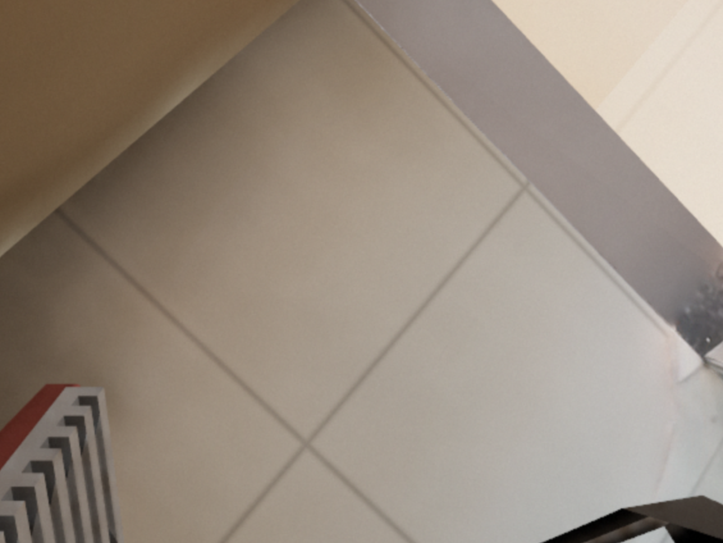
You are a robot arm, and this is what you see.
- Is the separation between the surface at (114, 525) and the camera under 0.05 m? (yes/no)
- No
- what's the real distance the surface at (443, 74) to the surface at (547, 82)
- Roughly 0.160 m.
- What's the distance to the surface at (549, 67) from the camera position?
- Approximately 1.165 m.
- Range to the surface at (547, 82)?
- The depth is 1.158 m.
